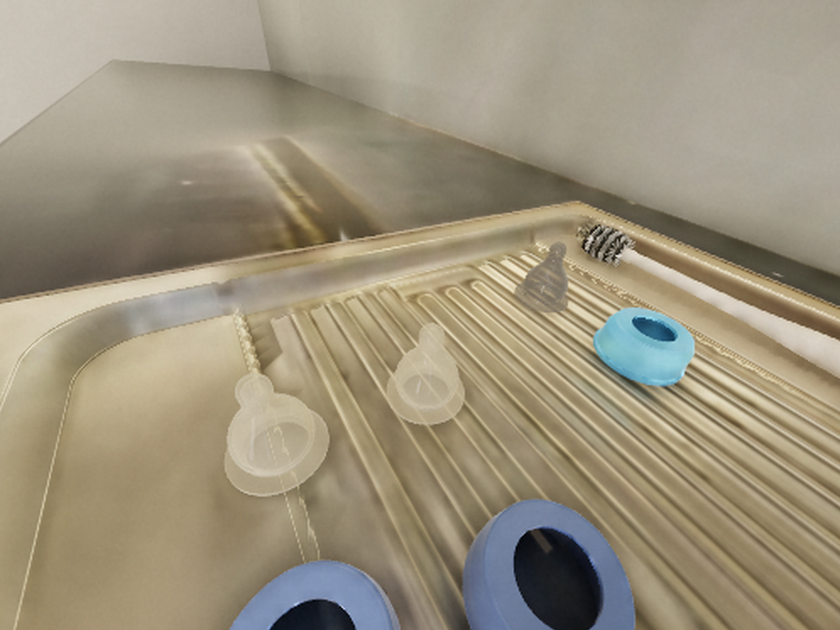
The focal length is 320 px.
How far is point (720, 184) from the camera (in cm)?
31.3
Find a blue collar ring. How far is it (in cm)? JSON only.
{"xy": [550, 591], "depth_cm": 8.3}
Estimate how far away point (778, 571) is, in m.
0.112
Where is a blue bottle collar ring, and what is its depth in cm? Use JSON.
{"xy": [666, 348], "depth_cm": 16.5}
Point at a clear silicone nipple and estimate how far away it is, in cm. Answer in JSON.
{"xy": [291, 446], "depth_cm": 11.2}
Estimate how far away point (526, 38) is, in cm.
43.7
